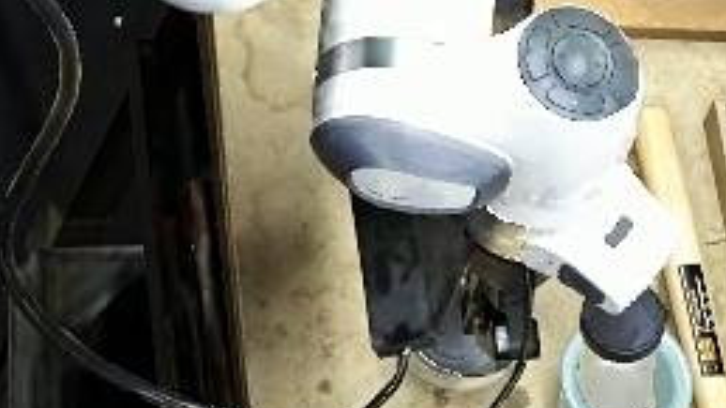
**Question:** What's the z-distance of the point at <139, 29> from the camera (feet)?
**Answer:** ~11.3 feet.

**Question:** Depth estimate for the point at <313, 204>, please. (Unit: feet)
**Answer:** ~10.5 feet.

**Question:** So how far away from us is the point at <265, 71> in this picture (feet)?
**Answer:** ~10.6 feet.

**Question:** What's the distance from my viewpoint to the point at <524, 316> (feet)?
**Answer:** ~9.6 feet.

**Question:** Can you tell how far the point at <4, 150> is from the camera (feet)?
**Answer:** ~13.7 feet.

